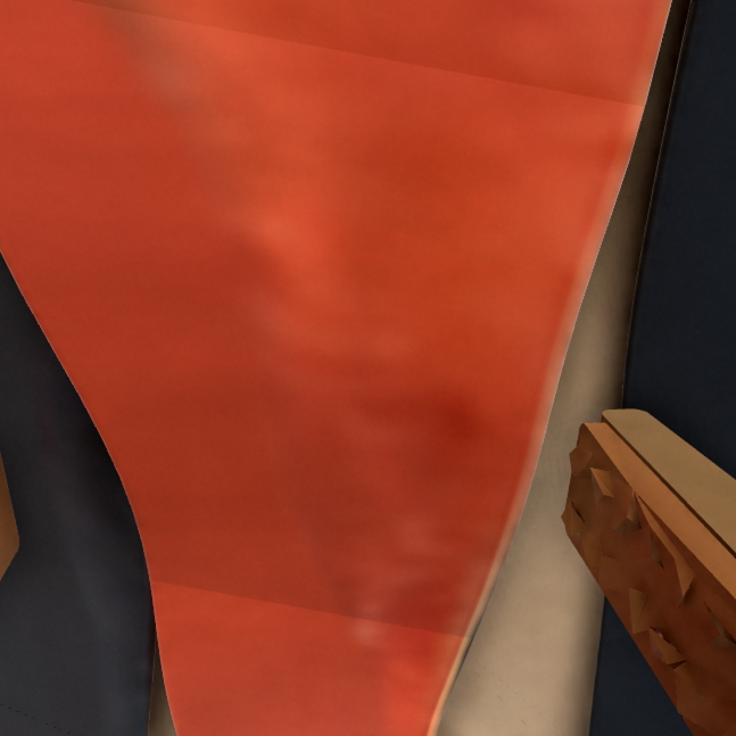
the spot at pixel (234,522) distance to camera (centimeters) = 6
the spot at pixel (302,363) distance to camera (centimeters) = 5
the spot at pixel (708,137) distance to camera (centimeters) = 7
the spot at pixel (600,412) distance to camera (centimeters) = 8
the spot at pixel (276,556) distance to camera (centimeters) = 6
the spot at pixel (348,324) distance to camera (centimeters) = 5
